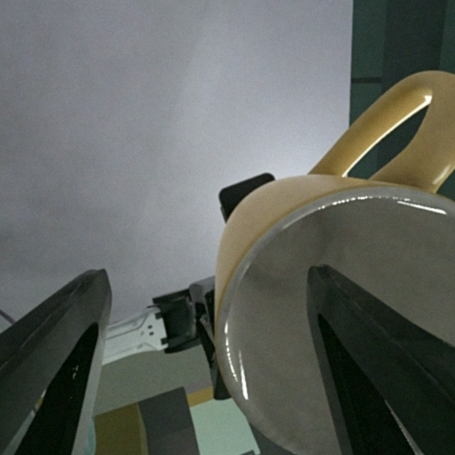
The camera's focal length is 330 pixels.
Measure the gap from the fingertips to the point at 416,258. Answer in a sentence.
The distance from the fingertips to the point at 416,258 is 82 mm.
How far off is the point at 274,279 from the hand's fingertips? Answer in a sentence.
The straight-line distance between the gripper tips and the point at 274,279 is 96 mm.
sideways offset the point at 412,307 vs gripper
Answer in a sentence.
The side-to-side move that centers the gripper on the point at 412,307 is 78 mm to the right.
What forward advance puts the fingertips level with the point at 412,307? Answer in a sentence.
Depth-wise, along the approach, the point at 412,307 lies in front of the fingers by 14 mm.
